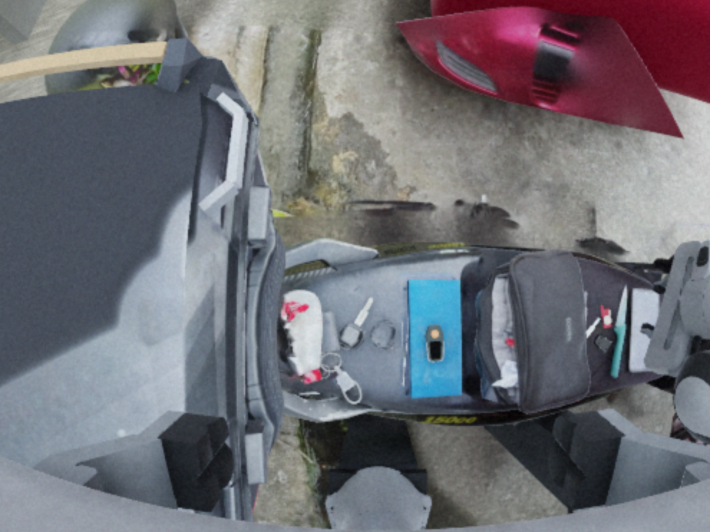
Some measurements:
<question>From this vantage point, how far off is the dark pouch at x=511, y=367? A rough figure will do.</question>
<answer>roughly 52cm</answer>
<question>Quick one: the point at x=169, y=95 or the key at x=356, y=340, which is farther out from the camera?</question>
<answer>the key at x=356, y=340</answer>
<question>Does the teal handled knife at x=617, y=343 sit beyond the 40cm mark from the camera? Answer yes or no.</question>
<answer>yes</answer>
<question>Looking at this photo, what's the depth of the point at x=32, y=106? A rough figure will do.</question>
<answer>roughly 24cm</answer>
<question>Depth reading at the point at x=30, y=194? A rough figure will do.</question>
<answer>roughly 23cm</answer>
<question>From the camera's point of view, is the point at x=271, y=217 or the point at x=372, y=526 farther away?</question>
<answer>the point at x=372, y=526</answer>
